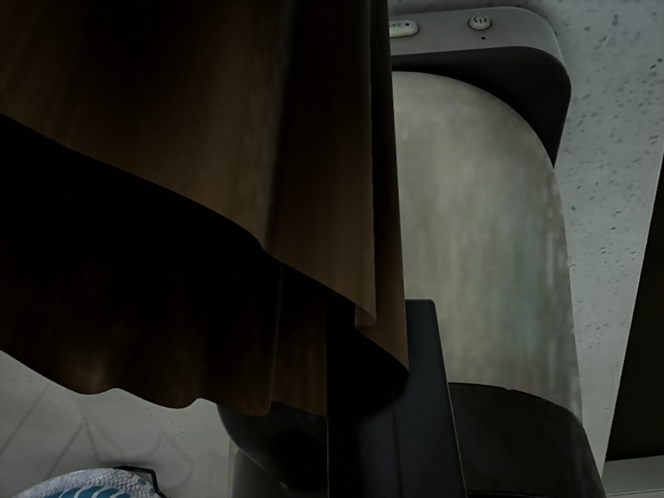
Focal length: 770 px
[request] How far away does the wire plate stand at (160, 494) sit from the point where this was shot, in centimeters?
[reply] 71.7
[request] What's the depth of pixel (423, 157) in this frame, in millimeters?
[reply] 279
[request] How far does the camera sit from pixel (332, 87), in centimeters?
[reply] 7.2
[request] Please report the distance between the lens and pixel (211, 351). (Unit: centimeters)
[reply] 13.7
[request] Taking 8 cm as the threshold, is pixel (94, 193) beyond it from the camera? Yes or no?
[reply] yes
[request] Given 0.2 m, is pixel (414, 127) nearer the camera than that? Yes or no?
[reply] no
